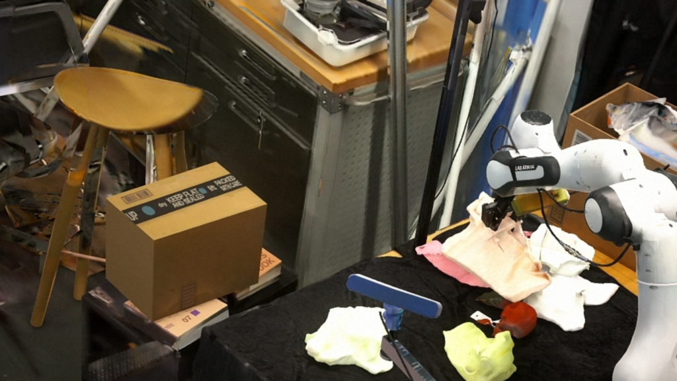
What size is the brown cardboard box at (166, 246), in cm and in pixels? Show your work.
Real span ≈ 42.8 cm
Edges: (105, 267), (265, 214)
Apparent span = √((265 - 105)² + (267 - 214)²) = 169 px
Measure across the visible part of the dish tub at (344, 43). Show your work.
Real span ≈ 26.7 cm
Edges: (284, 19), (372, 53)
Apparent span = √((372 - 284)² + (53 - 19)²) = 94 px
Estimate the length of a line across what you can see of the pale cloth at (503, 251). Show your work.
Real span ≈ 16.1 cm
Edges: (483, 282), (521, 227)
Apparent span = √((521 - 483)² + (282 - 227)²) = 67 px
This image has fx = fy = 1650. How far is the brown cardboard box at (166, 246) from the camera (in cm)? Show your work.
Distance from the camera = focal length × real span / apparent span = 1650 × 42.8 / 169 = 417.9 cm
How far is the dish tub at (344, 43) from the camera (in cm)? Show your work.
Distance from the camera = focal length × real span / apparent span = 1650 × 26.7 / 94 = 468.7 cm
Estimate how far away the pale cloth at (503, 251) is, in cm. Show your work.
Distance from the camera = focal length × real span / apparent span = 1650 × 16.1 / 67 = 396.5 cm
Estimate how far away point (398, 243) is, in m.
4.695
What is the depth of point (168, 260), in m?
4.054
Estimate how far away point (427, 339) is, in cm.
369.9
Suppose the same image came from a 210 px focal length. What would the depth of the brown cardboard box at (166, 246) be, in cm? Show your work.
Distance from the camera = focal length × real span / apparent span = 210 × 42.8 / 169 = 53.2 cm
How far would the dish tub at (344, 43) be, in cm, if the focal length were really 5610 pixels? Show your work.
Distance from the camera = focal length × real span / apparent span = 5610 × 26.7 / 94 = 1593.5 cm
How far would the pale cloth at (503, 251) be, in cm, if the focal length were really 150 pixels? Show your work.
Distance from the camera = focal length × real span / apparent span = 150 × 16.1 / 67 = 36.0 cm
